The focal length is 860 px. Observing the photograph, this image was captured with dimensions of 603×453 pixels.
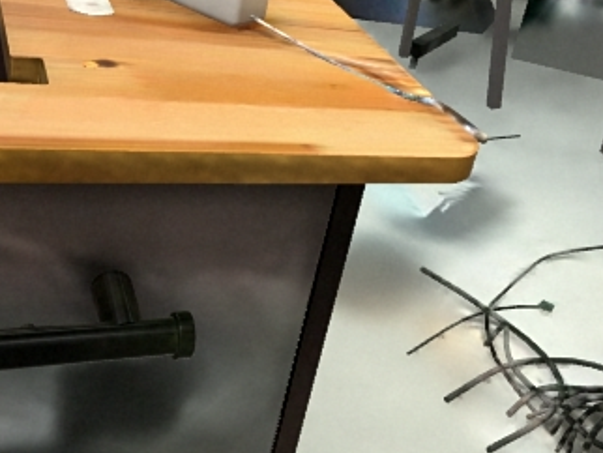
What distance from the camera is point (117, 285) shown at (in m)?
0.314

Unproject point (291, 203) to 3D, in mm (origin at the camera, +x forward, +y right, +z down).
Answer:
(331, -4, -9)

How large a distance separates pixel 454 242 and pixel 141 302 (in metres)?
1.171

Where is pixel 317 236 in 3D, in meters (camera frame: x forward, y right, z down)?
(0.344, 0.007, 0.004)

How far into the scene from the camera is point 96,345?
0.292 metres

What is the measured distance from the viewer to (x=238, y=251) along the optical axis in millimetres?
335

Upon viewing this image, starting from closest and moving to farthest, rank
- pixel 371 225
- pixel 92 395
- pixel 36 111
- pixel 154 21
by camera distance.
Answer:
pixel 36 111 < pixel 92 395 < pixel 154 21 < pixel 371 225

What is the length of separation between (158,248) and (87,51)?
8.7cm

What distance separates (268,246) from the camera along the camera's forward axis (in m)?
0.339

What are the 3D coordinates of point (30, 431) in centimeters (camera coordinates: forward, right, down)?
(35.0, -10.3, 7.8)

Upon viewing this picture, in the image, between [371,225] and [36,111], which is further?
[371,225]

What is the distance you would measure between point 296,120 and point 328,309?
8.7 centimetres

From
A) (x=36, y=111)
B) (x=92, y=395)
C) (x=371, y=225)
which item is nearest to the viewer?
(x=36, y=111)

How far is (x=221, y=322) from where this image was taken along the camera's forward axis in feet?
1.156

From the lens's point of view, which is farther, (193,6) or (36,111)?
(193,6)

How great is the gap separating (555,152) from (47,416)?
1.715 meters

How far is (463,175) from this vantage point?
0.339m

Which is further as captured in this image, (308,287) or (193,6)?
(193,6)

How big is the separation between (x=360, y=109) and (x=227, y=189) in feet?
0.231

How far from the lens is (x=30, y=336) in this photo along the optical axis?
28.5 centimetres

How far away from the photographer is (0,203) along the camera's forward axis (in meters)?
0.292

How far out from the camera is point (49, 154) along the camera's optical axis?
0.275 m

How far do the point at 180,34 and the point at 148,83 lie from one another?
0.060m
